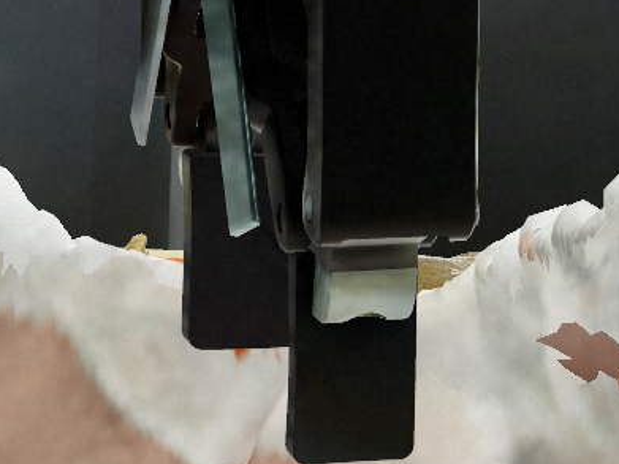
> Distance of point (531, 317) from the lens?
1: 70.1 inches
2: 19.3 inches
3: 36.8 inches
3
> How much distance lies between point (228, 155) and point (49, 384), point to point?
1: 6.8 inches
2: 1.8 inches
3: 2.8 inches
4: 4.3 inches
1
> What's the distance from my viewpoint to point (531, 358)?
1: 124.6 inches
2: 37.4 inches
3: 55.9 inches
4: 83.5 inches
2
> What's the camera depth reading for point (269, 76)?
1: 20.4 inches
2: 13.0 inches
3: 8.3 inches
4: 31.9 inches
4
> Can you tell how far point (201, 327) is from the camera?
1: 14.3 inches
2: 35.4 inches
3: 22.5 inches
2
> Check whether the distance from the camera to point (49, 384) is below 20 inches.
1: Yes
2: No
2
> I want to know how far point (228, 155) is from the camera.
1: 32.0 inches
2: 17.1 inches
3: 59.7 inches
1
